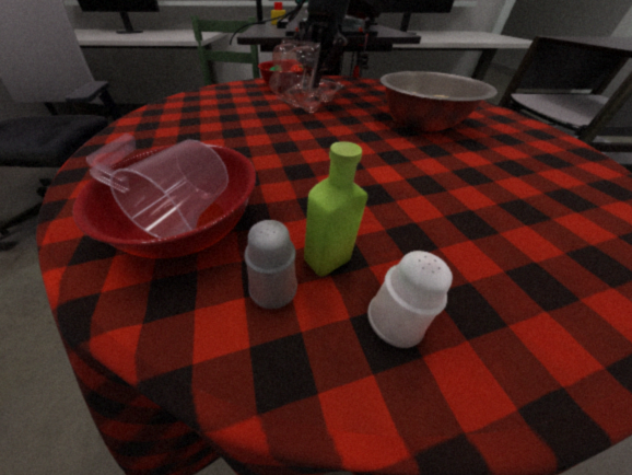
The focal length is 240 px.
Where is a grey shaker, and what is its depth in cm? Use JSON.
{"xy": [276, 290], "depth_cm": 18.6}
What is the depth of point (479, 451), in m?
0.138
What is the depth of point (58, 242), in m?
0.254
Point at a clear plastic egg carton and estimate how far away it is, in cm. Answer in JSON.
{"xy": [288, 89], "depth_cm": 45.9}
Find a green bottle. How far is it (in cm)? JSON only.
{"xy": [334, 243], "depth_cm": 19.6}
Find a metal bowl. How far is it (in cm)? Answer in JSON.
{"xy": [425, 113], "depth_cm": 42.0}
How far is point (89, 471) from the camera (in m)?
0.638
